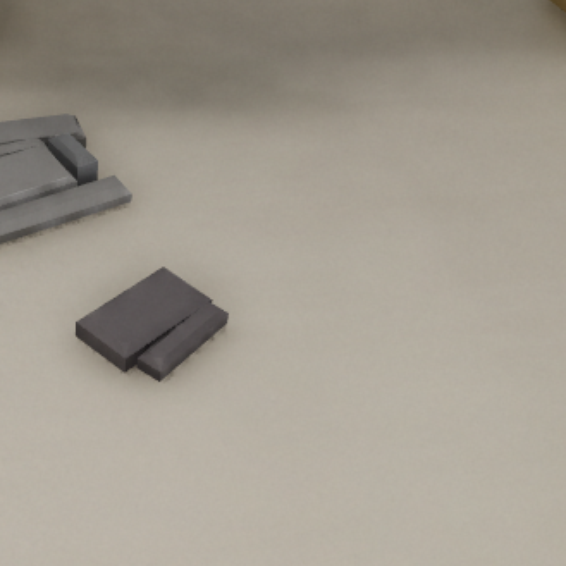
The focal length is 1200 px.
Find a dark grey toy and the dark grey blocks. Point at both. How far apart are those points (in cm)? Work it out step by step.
Dark grey toy: at (26, 188), depth ≈ 22.6 cm
Dark grey blocks: at (152, 334), depth ≈ 20.4 cm
Difference across the image ≈ 3.8 cm
Depth difference = 22.6 - 20.4 = 2.2 cm
Total distance = √(difference across the image² + depth difference²) = √(3.8² + 2.2²) = 4.4 cm
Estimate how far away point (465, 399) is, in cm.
20.8
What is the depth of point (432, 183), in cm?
24.9
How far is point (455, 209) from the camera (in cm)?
24.4
